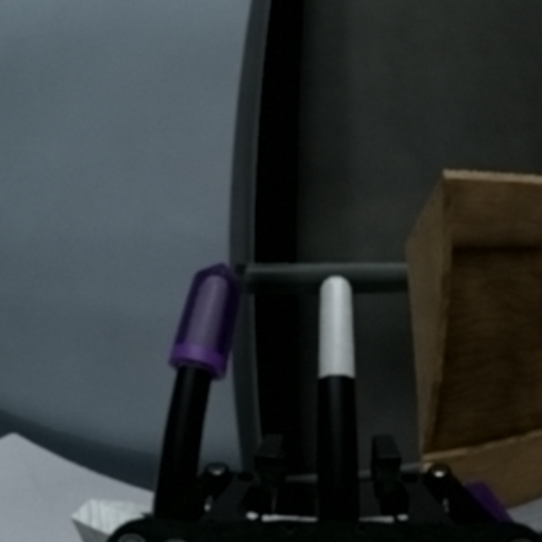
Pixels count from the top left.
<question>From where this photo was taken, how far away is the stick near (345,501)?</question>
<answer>10.1 centimeters</answer>
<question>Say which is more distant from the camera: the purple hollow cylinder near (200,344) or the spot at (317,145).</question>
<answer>The spot at (317,145)</answer>
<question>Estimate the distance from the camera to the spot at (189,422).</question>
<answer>13.1 centimeters</answer>
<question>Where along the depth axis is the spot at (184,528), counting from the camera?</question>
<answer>6.0 centimeters</answer>
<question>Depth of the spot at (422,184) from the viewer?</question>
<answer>52.8 centimeters</answer>
